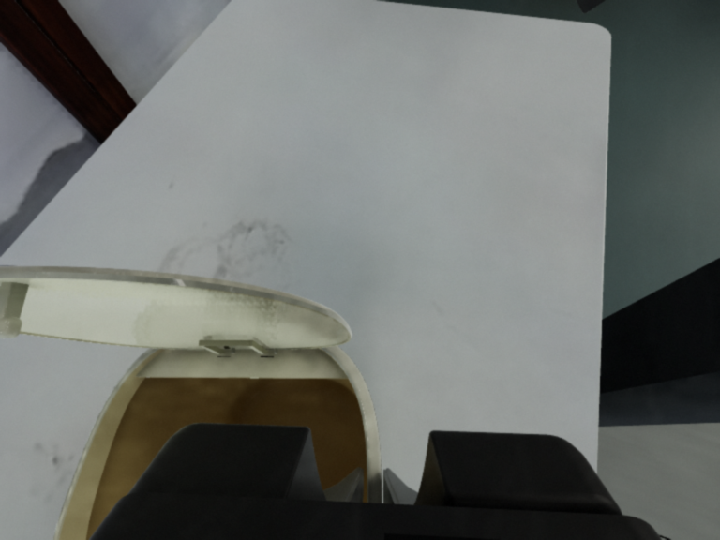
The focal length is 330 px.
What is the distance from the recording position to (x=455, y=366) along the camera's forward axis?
11.30 inches

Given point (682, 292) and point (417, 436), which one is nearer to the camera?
point (417, 436)

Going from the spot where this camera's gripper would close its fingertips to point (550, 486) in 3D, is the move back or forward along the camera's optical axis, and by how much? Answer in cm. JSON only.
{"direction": "back", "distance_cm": 10.3}

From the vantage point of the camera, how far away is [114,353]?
0.31 metres

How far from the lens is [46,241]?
37.6 centimetres

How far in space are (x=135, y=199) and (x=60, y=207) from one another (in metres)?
0.09

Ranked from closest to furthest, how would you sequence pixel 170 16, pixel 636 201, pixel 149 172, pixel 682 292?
pixel 149 172, pixel 682 292, pixel 170 16, pixel 636 201

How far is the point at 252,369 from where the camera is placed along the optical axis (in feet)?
0.54

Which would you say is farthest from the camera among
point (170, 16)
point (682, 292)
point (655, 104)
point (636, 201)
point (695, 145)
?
point (655, 104)

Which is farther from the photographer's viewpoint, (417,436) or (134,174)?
(134,174)

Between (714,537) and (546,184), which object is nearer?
(546,184)

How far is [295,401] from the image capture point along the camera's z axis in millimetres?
281

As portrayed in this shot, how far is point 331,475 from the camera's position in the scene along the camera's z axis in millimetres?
256

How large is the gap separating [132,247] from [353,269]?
0.25 meters

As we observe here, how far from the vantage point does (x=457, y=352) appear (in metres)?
0.29

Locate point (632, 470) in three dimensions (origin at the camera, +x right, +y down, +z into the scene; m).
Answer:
(0.669, 0.492, 0.814)

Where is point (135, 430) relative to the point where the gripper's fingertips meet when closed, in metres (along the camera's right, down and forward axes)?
(-0.127, -0.002, 0.037)

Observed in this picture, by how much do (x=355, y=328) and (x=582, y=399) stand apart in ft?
0.64

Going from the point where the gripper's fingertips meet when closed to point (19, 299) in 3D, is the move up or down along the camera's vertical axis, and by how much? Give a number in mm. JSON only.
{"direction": "up", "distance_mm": 83}

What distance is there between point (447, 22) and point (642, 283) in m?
1.03

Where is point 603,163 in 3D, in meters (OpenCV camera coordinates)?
(0.274, -0.120, 0.374)

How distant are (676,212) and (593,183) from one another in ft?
3.84

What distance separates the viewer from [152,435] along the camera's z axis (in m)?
0.19

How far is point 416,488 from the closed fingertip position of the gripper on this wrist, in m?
0.14

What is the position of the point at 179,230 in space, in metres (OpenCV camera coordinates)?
(-0.202, -0.045, 0.371)

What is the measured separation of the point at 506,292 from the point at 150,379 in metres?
0.29

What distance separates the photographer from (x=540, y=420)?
0.26 m
